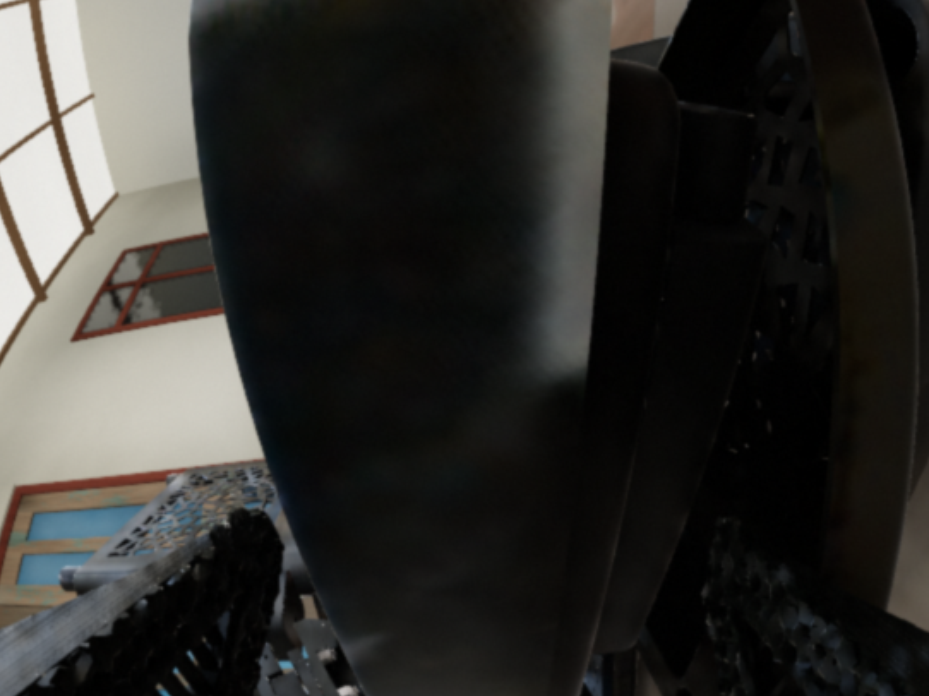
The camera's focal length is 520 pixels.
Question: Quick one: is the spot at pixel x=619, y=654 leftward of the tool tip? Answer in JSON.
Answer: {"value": false}

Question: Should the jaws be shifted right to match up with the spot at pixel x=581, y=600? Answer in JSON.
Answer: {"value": true}

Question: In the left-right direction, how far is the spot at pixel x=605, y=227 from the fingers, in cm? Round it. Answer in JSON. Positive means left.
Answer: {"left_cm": -2}

